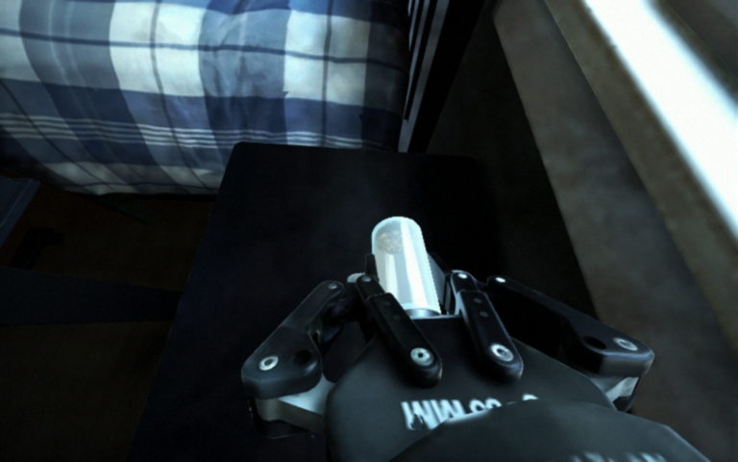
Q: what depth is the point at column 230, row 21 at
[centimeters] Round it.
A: 40 centimeters
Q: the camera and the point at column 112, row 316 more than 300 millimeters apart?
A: Yes
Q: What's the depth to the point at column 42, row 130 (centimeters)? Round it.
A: 44 centimeters
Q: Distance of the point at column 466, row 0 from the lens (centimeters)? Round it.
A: 26 centimeters
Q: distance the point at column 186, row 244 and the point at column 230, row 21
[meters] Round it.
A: 0.88 meters
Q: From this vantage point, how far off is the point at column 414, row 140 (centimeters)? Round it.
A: 47 centimeters
